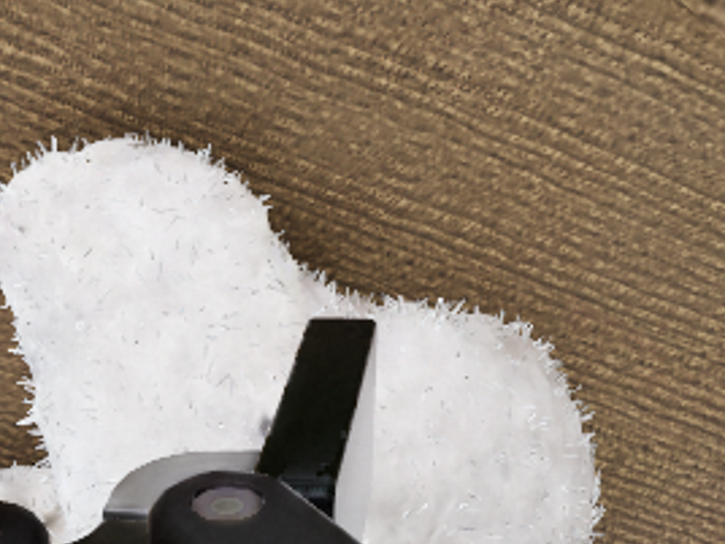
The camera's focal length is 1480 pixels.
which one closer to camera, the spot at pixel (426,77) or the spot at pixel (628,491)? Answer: The spot at pixel (426,77), by the look of it.
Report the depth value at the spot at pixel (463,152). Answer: 27.7 cm or so.
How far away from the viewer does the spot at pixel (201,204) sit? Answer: It's roughly 24.5 cm from the lens.
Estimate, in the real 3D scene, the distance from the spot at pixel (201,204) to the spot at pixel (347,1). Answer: About 4.5 cm.
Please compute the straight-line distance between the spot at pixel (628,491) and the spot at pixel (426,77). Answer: Roughly 11.9 cm in a straight line.
